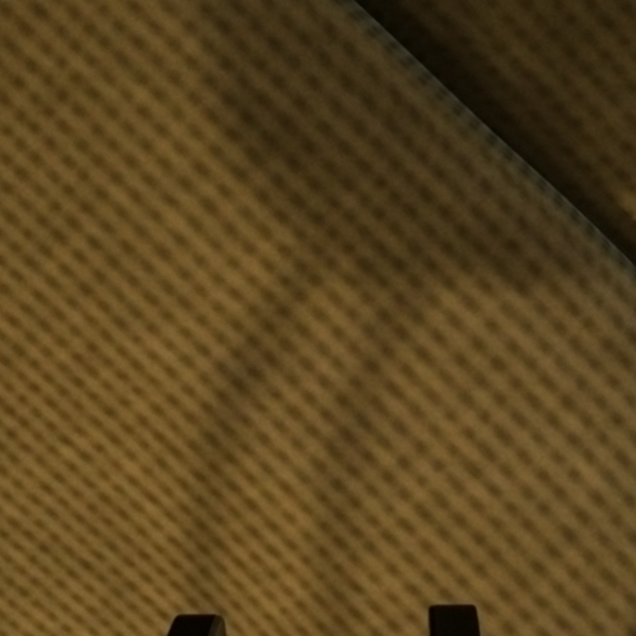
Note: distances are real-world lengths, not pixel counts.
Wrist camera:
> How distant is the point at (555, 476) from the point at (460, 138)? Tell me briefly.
Looks like 3.4 inches.
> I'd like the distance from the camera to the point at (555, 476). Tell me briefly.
About 7.6 inches.
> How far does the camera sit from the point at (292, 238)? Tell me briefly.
I'd estimate 7.7 inches.
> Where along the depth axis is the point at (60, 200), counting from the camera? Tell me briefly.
Looks like 8.1 inches.
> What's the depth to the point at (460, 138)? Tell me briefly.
About 7.5 inches from the camera.
